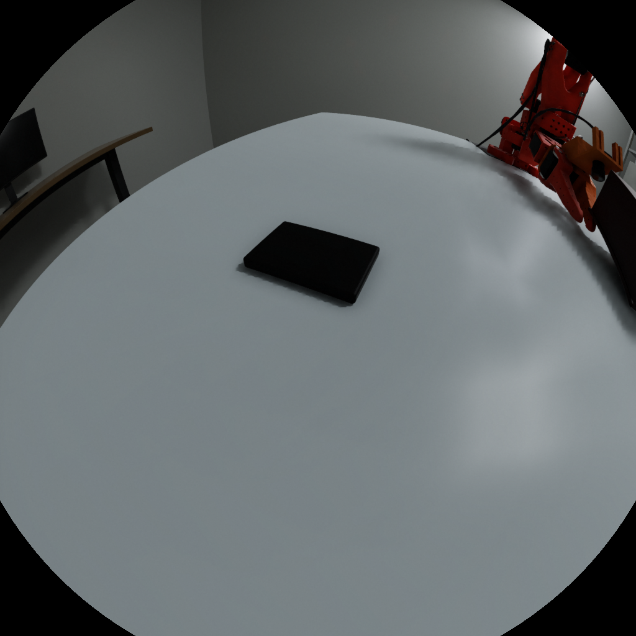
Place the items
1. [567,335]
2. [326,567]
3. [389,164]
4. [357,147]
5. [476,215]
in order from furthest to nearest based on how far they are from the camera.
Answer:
1. [357,147]
2. [389,164]
3. [476,215]
4. [567,335]
5. [326,567]

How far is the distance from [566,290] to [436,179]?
10.9 cm

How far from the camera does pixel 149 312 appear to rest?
0.208 feet

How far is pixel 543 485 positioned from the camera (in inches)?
1.31

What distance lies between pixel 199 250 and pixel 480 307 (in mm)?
96

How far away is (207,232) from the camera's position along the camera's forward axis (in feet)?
0.292

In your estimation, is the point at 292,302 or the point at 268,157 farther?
the point at 268,157

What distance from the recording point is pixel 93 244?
0.297ft

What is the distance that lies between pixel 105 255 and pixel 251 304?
84 mm

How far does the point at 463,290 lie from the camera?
7.2 cm

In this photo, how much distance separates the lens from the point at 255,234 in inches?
3.44

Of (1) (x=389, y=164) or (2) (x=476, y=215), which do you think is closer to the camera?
(2) (x=476, y=215)

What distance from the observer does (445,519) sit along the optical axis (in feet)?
0.109

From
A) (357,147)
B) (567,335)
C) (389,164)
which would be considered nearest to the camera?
(567,335)

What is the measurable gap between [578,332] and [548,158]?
9.63 inches

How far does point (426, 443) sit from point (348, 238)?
63mm

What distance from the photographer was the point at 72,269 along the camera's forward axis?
78 mm

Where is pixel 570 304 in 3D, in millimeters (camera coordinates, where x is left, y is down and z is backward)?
(-112, -6, -72)

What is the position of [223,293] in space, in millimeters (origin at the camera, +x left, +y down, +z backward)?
(27, -7, -68)

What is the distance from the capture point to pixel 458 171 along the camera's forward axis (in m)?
0.166

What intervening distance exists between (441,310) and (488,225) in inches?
3.15

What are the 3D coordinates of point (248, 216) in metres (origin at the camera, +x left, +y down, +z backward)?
(0.029, -0.042, -0.096)

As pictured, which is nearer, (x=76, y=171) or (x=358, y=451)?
(x=358, y=451)
